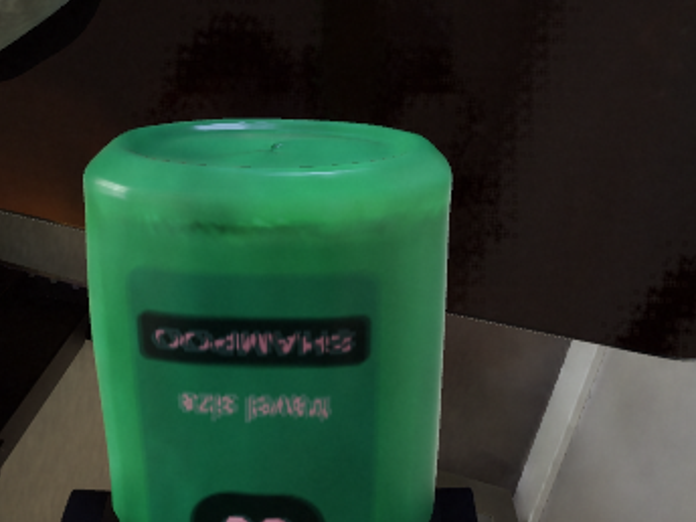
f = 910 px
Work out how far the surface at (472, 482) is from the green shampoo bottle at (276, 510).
approx 1.235 m
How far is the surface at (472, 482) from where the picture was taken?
I'd say 1.288 m.
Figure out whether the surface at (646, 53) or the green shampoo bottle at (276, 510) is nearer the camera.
The green shampoo bottle at (276, 510) is in front.
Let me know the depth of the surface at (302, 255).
0.089 m.
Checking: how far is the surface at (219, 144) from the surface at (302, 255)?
roughly 0.019 m
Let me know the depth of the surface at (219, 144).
I'd say 0.100 m.
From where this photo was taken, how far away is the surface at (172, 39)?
The camera is 0.327 m from the surface at (172, 39).
